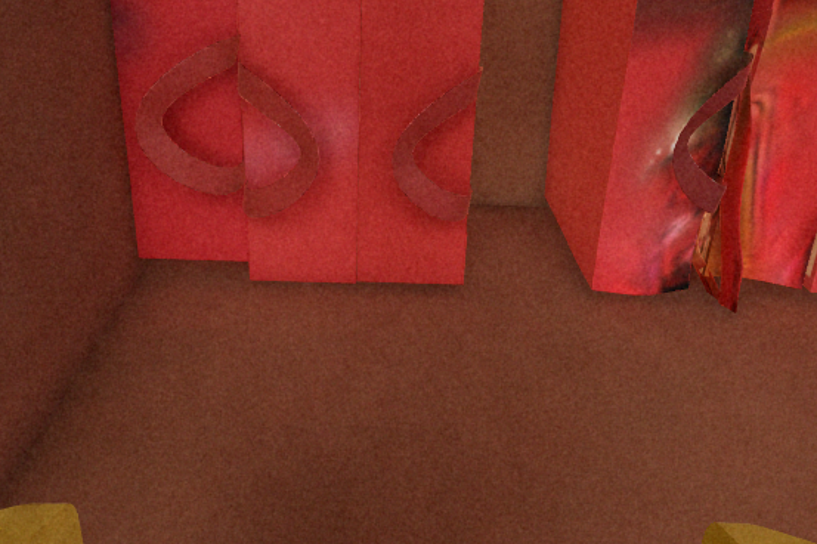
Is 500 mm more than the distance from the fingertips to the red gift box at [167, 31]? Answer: Yes
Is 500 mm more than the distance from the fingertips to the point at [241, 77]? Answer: Yes
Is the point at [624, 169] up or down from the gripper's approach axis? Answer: Down
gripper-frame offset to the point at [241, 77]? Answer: Left by 76 mm, down by 24 mm and forward by 314 mm
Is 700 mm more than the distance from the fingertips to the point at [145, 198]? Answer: Yes
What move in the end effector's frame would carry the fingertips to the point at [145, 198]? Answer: Left by 133 mm, down by 88 mm and forward by 326 mm
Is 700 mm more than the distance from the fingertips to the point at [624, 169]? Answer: Yes
